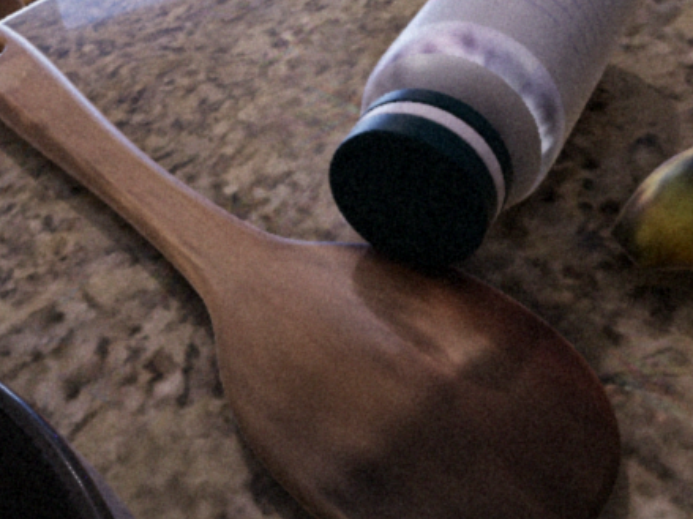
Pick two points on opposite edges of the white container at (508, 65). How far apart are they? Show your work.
Real size ≈ 4.5 cm
Edges: (420, 10), (582, 111)
Apparent size = √((582 - 420)² + (111 - 10)²) = 191 px
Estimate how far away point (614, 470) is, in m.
0.117
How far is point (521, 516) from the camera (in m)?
0.115
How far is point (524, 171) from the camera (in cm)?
13.6
